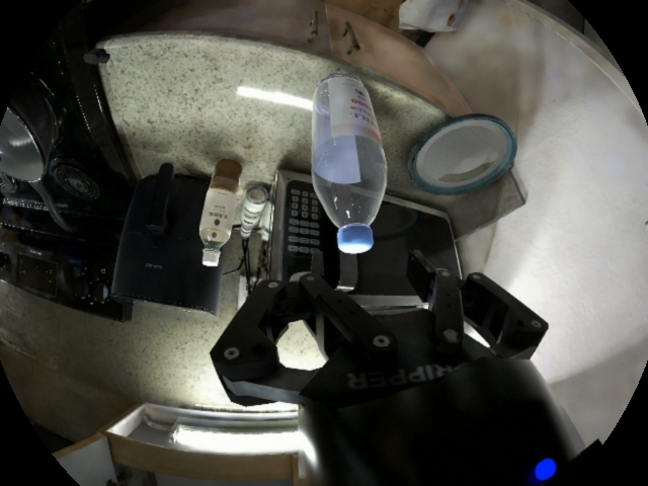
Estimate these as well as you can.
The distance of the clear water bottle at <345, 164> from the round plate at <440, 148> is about 32.3 cm.
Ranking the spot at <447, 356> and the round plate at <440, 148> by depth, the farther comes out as the round plate at <440, 148>.
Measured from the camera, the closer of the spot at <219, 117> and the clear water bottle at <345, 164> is the clear water bottle at <345, 164>.
